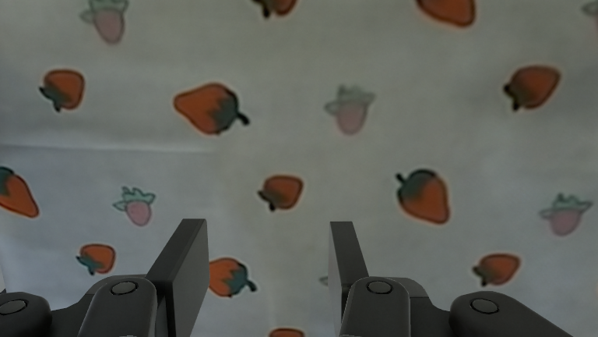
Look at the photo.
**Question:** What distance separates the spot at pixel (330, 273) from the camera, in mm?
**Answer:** 129 millimeters

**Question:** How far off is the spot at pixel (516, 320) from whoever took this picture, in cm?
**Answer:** 8.0 centimeters

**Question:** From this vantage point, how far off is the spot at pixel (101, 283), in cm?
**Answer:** 10.2 centimeters

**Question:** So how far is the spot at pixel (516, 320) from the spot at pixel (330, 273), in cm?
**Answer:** 5.7 centimeters

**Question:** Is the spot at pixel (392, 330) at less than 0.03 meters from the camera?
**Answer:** no

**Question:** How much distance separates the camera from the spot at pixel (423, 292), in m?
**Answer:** 0.100 meters

